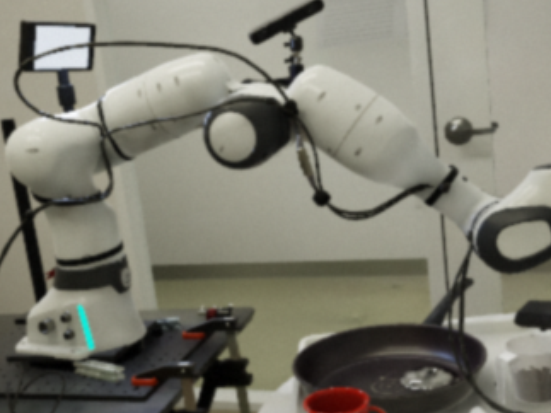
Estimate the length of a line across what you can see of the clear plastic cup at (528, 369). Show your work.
True size ≈ 10.8 cm
Edges: (528, 334), (528, 404)
Size in pixels = 404 - 334 = 70 px
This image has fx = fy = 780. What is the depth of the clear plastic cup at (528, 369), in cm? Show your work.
Depth = focal length · true size / size in pixels = 780 · 10.8 / 70 = 120.3 cm
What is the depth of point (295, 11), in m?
1.66
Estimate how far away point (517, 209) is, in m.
1.03
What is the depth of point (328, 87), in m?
1.06
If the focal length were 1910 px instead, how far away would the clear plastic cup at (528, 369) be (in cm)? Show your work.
Depth = focal length · true size / size in pixels = 1910 · 10.8 / 70 = 294.7 cm
